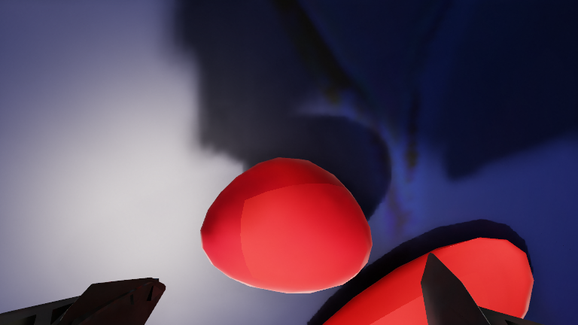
I need to know whether the spot at pixel (x=473, y=4) is less than 4 cm from the hand's fingertips. Answer yes or no.

no

I need to know whether the spot at pixel (x=146, y=198) is less than 4 cm from the hand's fingertips. Answer yes or no.

no

I need to know whether the spot at pixel (x=159, y=235) is less than 3 cm from the hand's fingertips. Answer yes or no.

no

